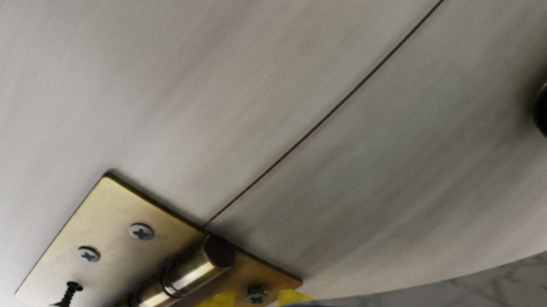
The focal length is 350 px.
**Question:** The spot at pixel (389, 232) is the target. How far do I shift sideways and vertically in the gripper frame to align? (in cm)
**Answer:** right by 4.3 cm, then up by 2.2 cm

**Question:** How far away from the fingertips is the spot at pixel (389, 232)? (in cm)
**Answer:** 4.9 cm

